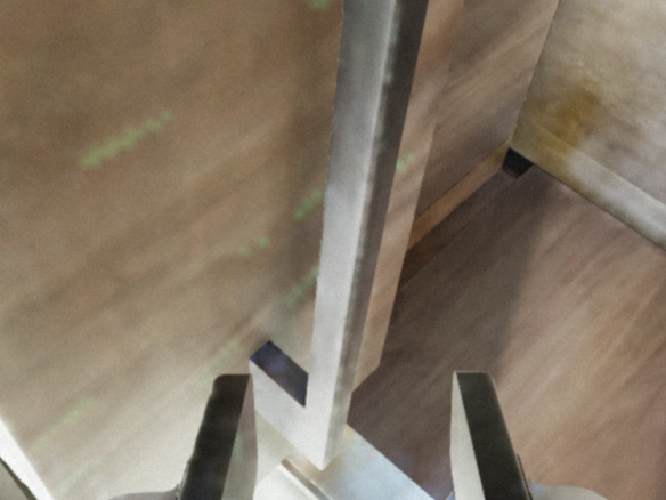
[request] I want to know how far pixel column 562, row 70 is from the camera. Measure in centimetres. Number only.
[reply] 100.7
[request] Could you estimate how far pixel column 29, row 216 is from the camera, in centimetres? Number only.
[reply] 13.0
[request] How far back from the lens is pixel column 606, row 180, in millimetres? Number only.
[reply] 1064
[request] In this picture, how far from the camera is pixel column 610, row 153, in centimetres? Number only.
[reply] 103.1
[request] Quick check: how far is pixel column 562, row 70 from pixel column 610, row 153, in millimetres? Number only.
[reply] 131
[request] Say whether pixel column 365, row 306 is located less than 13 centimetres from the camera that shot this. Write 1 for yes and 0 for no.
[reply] 0
